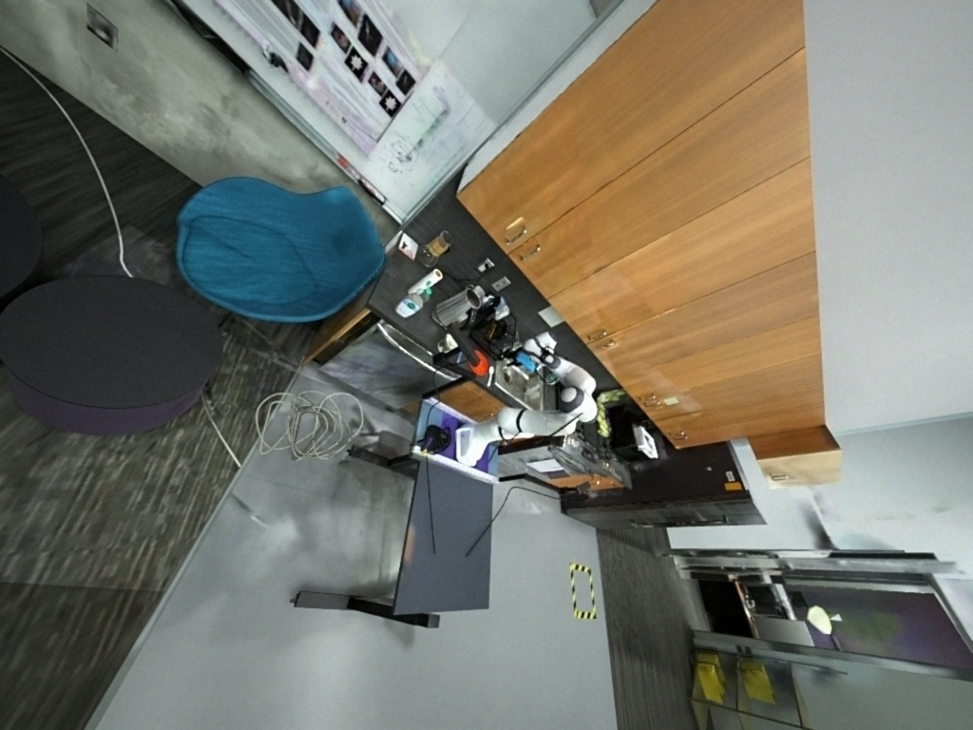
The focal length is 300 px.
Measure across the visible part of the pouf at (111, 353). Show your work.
Actual size: about 61.2 cm
Opposite edges: (111, 274), (111, 435)
Size in the image = 435 - 274 = 161 px
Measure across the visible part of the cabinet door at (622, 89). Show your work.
Actual size: about 34.8 cm
Opposite edges: (599, 56), (662, 145)
Size in the image = sqrt((662 - 599)^2 + (145 - 56)^2) = 109 px
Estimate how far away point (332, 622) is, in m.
1.552
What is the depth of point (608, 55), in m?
0.884
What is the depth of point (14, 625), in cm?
94.8
